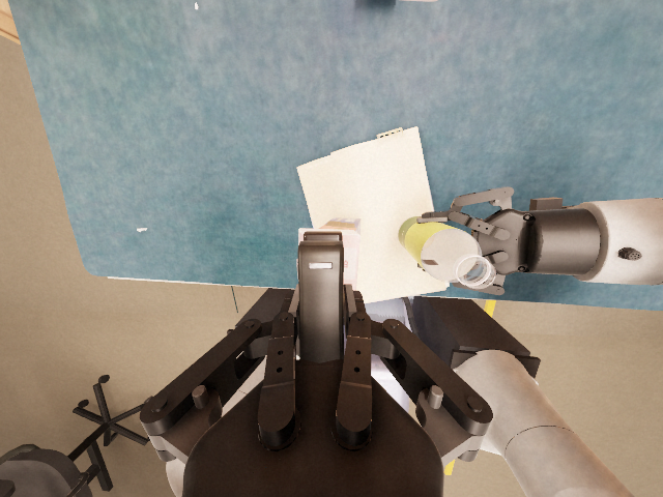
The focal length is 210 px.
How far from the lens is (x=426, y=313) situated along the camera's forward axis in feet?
2.159

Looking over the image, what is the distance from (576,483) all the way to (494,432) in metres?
0.107

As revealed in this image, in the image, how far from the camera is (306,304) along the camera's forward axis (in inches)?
4.89

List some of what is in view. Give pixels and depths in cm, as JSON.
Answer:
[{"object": "bottle", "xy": [439, 258], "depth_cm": 22.0}, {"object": "black stapler", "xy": [315, 300], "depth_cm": 12.4}]

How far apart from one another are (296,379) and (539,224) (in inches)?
11.39

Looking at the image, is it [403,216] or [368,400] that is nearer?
[368,400]

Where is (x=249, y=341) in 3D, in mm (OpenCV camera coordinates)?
(-44, 49, 114)

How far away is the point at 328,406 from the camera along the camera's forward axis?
0.082 metres

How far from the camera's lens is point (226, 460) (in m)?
0.067

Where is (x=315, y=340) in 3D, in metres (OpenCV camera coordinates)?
(-0.010, 0.055, 0.128)

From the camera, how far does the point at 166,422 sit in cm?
7.9

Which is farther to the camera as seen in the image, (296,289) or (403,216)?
(403,216)

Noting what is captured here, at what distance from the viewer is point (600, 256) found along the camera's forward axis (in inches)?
8.32

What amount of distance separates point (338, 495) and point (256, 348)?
0.253ft

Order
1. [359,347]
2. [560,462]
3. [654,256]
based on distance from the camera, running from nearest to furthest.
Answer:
1. [359,347]
2. [654,256]
3. [560,462]

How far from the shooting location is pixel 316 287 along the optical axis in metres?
0.123

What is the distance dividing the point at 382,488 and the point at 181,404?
7.7 cm

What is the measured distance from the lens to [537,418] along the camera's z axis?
327 mm
